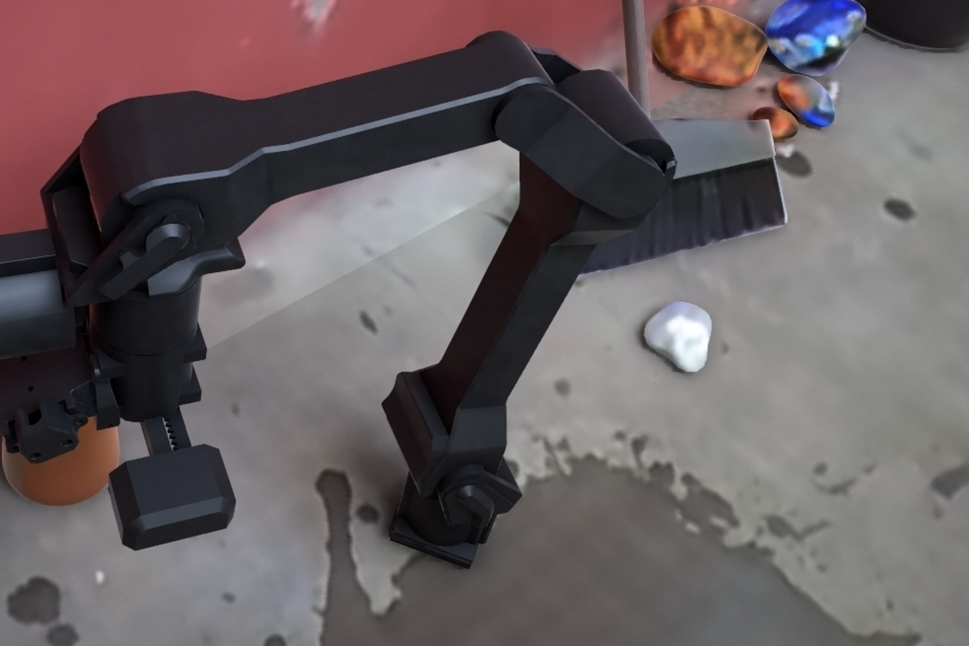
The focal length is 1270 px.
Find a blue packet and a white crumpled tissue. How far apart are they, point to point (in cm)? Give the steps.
Blue packet: pixel (809, 20), depth ≈ 138.9 cm
White crumpled tissue: pixel (689, 324), depth ≈ 110.0 cm
Difference across the image ≈ 37.7 cm
Depth difference = 138.9 - 110.0 = 28.9 cm
Straight-line distance = sqrt(difference across the image^2 + depth difference^2) = sqrt(37.7^2 + 28.9^2) = 47.5 cm
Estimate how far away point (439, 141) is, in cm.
62.5
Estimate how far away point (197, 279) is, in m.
0.637
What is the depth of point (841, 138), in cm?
135.5
